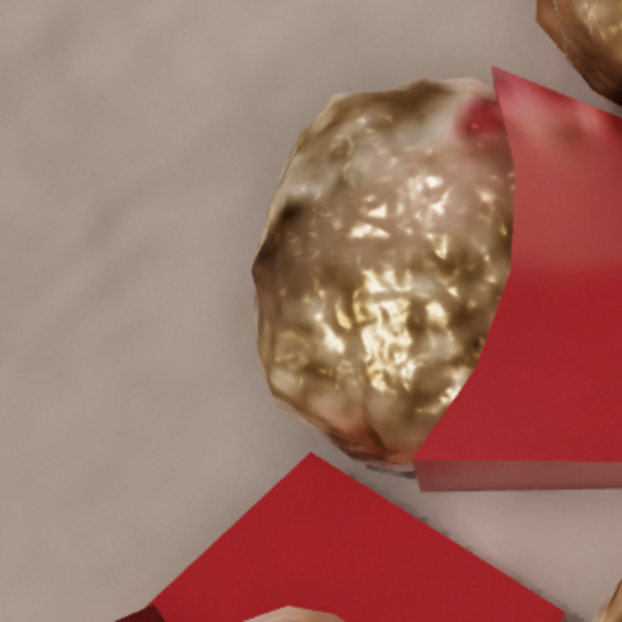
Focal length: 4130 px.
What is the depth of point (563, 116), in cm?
76.2
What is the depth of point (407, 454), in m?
0.752
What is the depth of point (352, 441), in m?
0.757
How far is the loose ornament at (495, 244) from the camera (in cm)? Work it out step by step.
True size ≈ 7.8 cm
Edge pixels: (450, 491), (526, 80)
Size in pixels = √((526 - 450)² + (491 - 80)²) = 418 px
Distance = focal length × true size / size in pixels = 4130 × 7.8 / 418 = 77.1 cm
